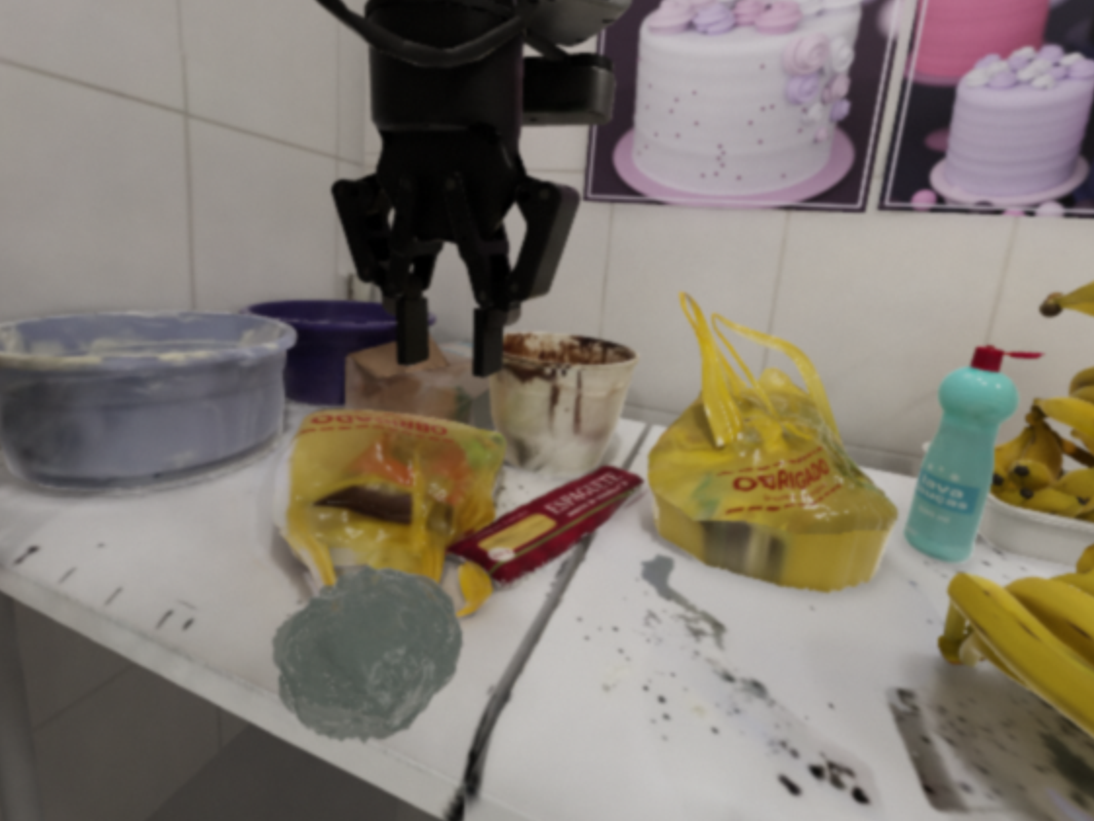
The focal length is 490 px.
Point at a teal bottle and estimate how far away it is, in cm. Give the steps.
Location: (942, 523)
Edges: (929, 557), (986, 370)
Size in pixels = √((986 − 929)² + (557 − 370)²) = 195 px
Real size ≈ 20.8 cm
Distance from the camera = focal length × real size / size in pixels = 490 × 20.8 / 195 = 52.3 cm
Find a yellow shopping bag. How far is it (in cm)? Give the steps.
Location: (443, 480)
Edges: (275, 492), (495, 512)
Size in pixels = √((495 − 275)² + (512 − 492)²) = 221 px
Real size ≈ 20.1 cm
Distance from the camera = focal length × real size / size in pixels = 490 × 20.1 / 221 = 44.6 cm
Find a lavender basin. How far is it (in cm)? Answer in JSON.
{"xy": [201, 410], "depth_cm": 53.2}
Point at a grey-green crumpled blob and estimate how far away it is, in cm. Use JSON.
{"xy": [334, 683], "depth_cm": 28.1}
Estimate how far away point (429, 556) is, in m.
0.429
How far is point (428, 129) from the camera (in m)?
0.238
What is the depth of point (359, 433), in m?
0.479
